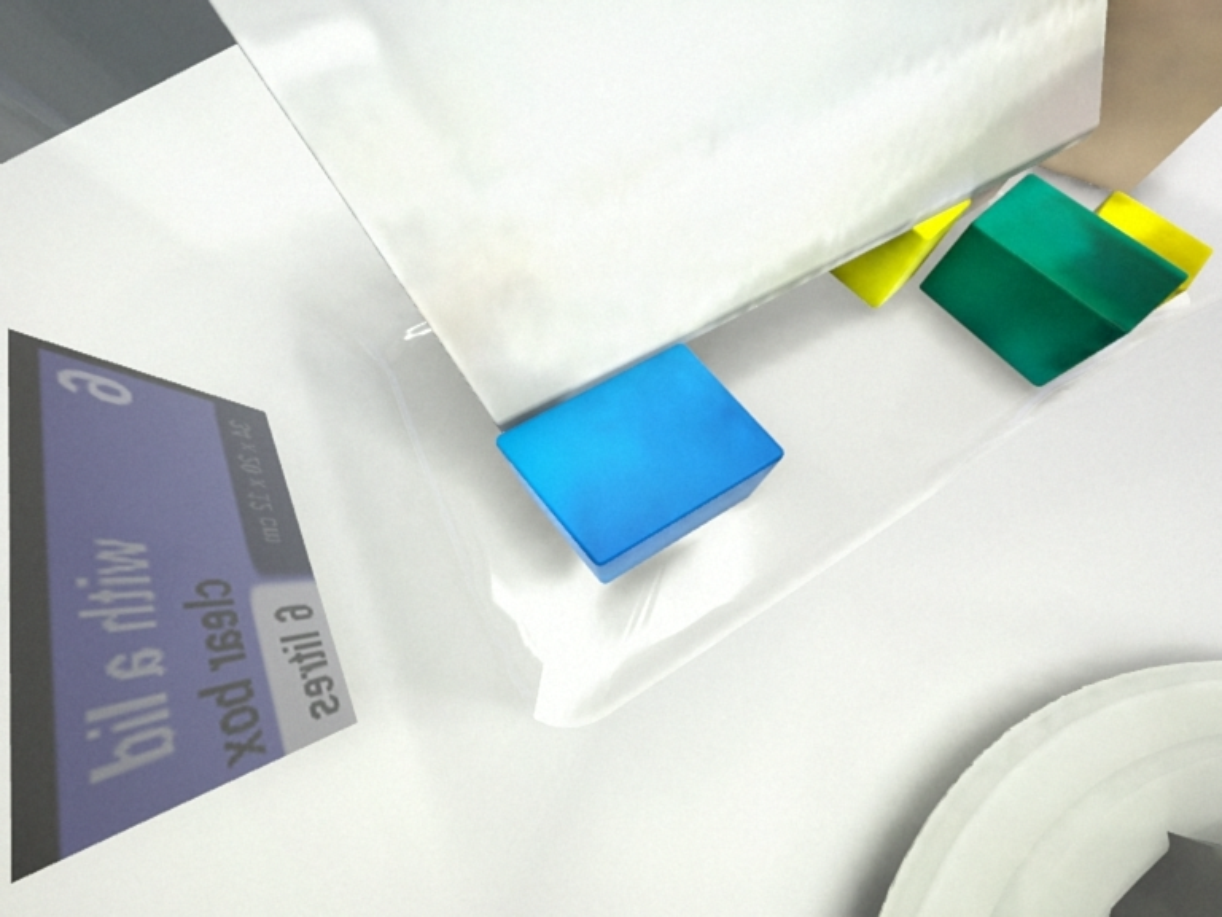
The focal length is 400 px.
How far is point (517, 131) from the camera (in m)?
0.086
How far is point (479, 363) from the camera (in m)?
0.094
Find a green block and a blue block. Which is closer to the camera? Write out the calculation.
Green block: pixel (1027, 304), depth ≈ 12.8 cm
Blue block: pixel (648, 437), depth ≈ 9.8 cm
Comparison: 9.8 < 12.8
Answer: blue block
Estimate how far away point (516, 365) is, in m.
0.097
